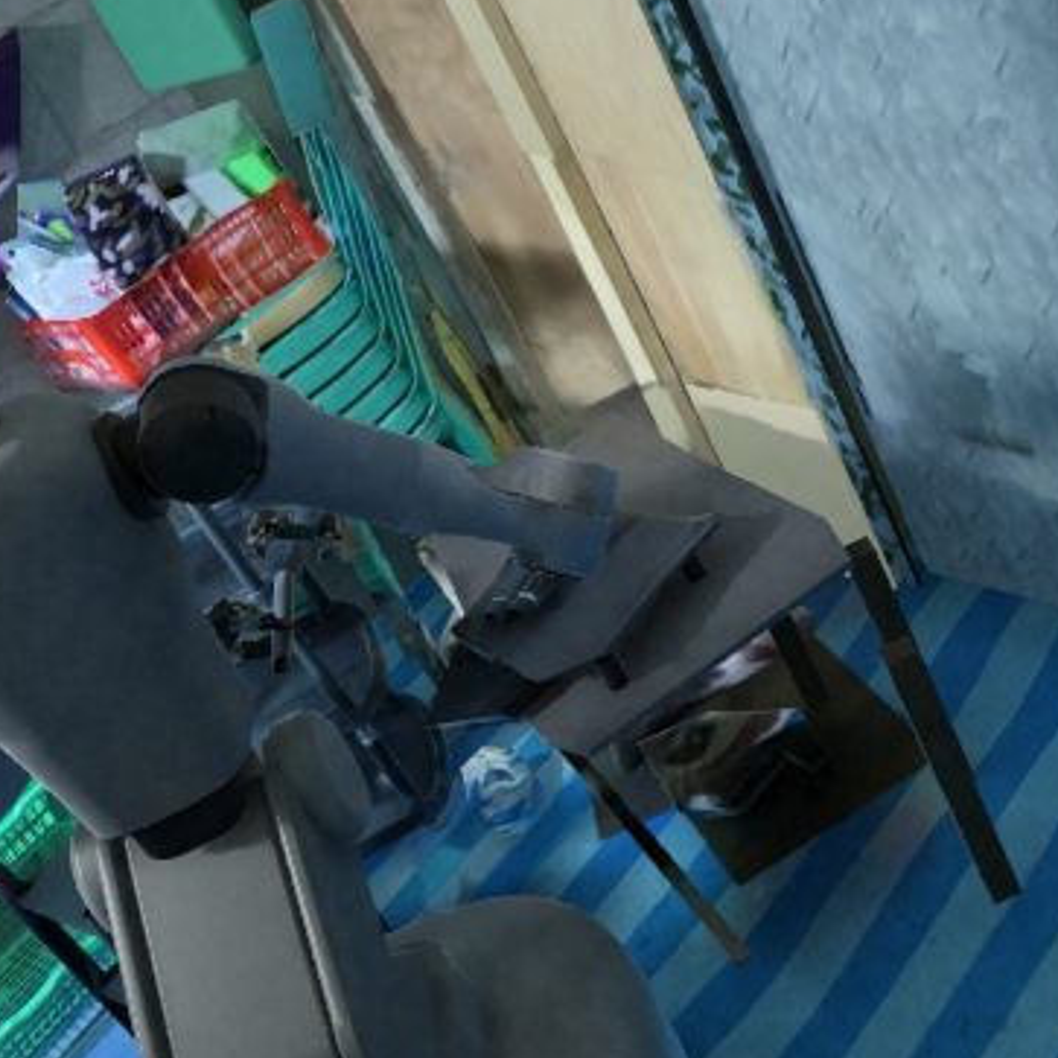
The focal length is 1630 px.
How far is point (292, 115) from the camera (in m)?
2.427
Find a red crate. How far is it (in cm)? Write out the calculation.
Location: (153, 327)
Opposite edges: (49, 377), (314, 204)
Size in pixels = sqrt((314 - 49)**2 + (377 - 204)**2) = 316 px
Real size ~ 49.4 cm
Depth = focal length * real size / size in pixels = 1630 * 49.4 / 316 = 254.8 cm
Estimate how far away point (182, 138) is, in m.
2.366
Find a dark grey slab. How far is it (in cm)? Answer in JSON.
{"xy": [601, 628], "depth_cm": 186.9}
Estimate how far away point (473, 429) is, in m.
2.765
